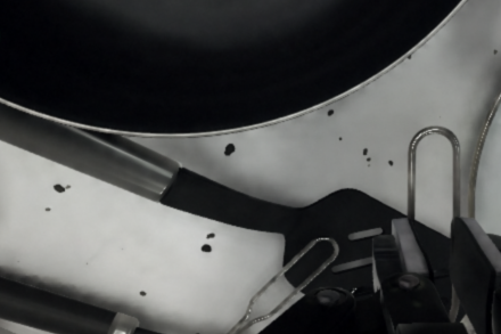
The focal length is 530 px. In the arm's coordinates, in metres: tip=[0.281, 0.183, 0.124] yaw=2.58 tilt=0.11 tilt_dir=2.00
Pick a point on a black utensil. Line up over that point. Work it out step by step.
Black utensil: at (6, 306)
Where the gripper would land: (363, 131)
Gap right in the picture ≈ -0.187 m
Gap up in the picture ≈ -0.079 m
Picture right, in the arm's axes = (cos(yaw), sin(yaw)) = (cos(2.58), sin(2.58)) = (-0.846, 0.533)
Picture up, in the arm's axes = (-sin(yaw), cos(yaw)) = (-0.533, -0.846)
Move = gap right × picture right + gap up × picture up = -0.187 × (-0.846, 0.533) + (-0.079) × (-0.533, -0.846) = (0.200, -0.033) m
Target = tip + move = (0.281, 0.183) + (0.200, -0.033) = (0.481, 0.150) m
Distance to move = √(0.200² + (-0.033)²) = 0.203 m
Lined up to begin with (within 0.02 m)? 0.203 ≥ 0.02, so no
